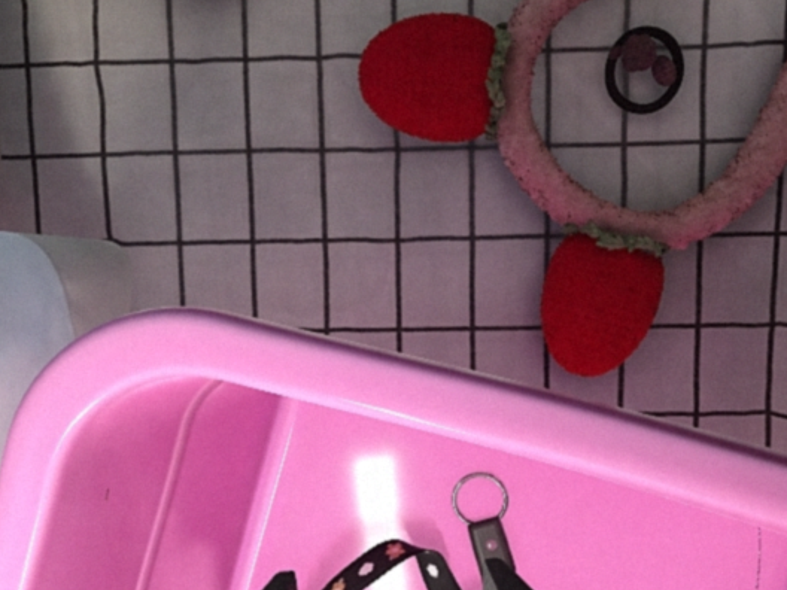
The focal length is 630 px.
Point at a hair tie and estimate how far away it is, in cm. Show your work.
Location: (634, 54)
Edge pixels: (644, 25), (644, 114)
Size in the image = 114 - 25 = 89 px
Actual size ≈ 4.3 cm
Distance from the camera = focal length · actual size / size in the image = 630 · 4.3 / 89 = 30.4 cm
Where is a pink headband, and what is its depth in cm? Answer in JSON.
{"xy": [598, 303], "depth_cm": 29.3}
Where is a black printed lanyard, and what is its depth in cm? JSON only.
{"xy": [443, 589], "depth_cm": 34.3}
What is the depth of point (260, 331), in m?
0.149
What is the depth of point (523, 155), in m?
0.295
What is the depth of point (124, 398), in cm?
15.9
